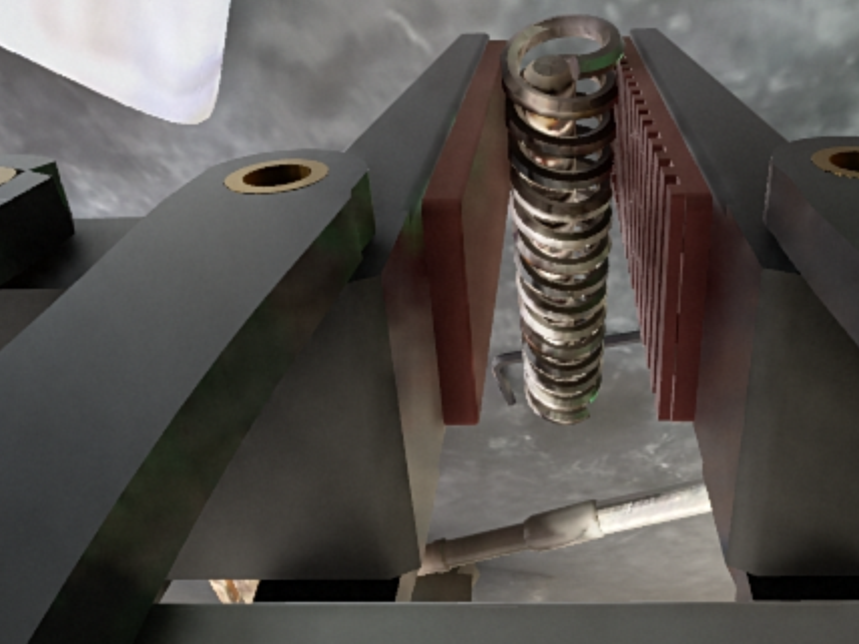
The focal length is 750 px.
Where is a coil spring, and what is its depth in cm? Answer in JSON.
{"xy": [546, 243], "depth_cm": 12.0}
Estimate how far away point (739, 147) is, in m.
0.063
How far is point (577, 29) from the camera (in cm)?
10.4
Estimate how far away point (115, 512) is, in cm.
2.1
